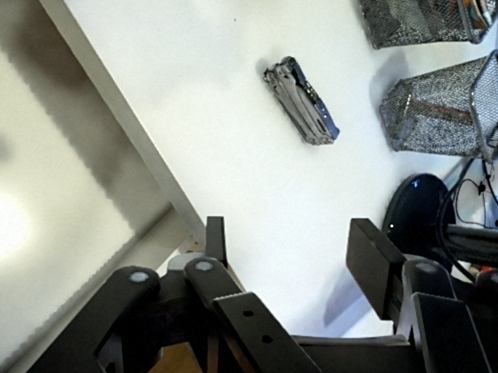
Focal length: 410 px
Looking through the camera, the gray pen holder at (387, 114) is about 51 centimetres away.
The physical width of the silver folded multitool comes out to 4 centimetres.
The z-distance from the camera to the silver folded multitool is 37 centimetres.
